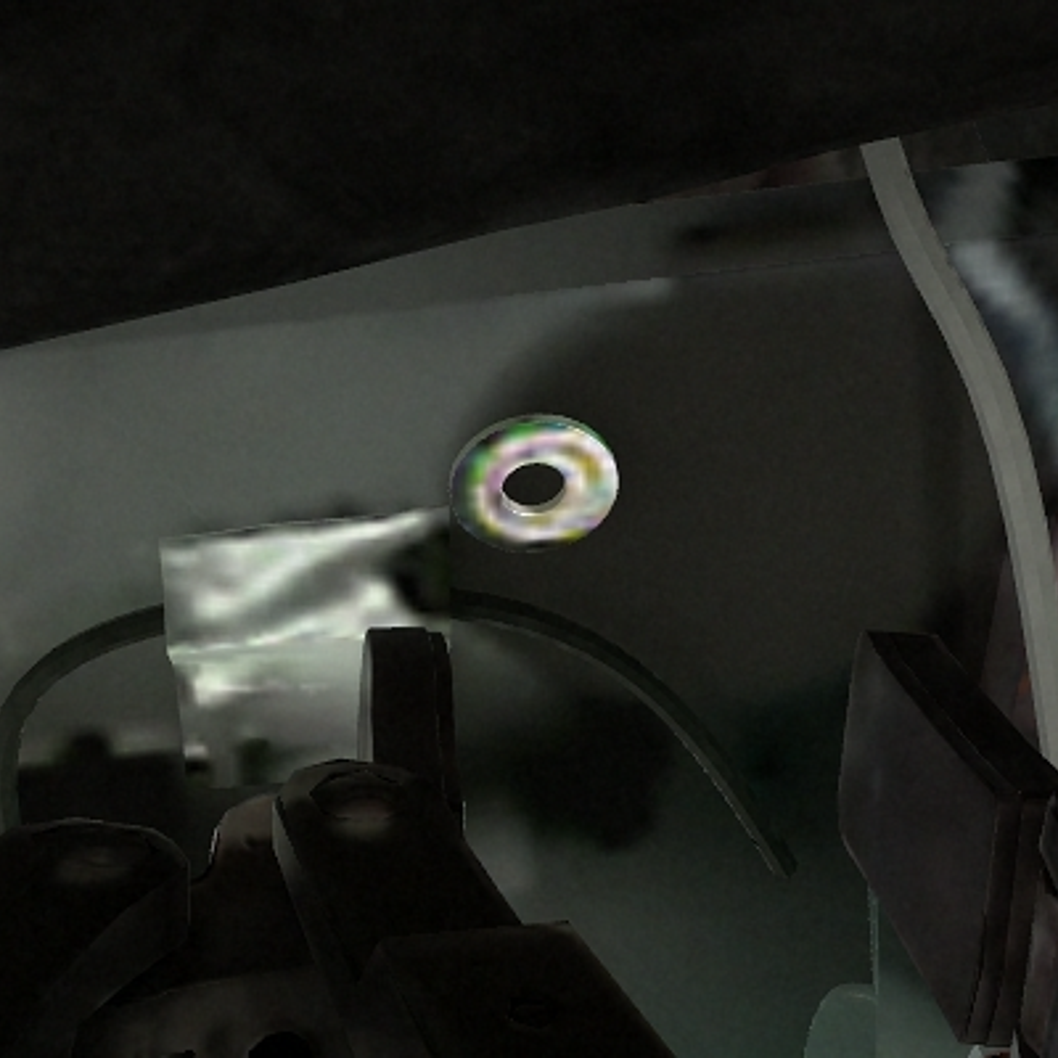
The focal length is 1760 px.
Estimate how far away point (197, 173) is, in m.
0.160
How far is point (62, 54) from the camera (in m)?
0.152
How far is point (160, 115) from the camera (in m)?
0.156
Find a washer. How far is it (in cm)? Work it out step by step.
Position in the image: (538, 532)
Edge pixels: (449, 484), (618, 484)
Size in the image = 618 - 449 = 169 px
True size ≈ 2.3 cm
Distance from the camera = focal length * true size / size in the image = 1760 * 2.3 / 169 = 24.0 cm
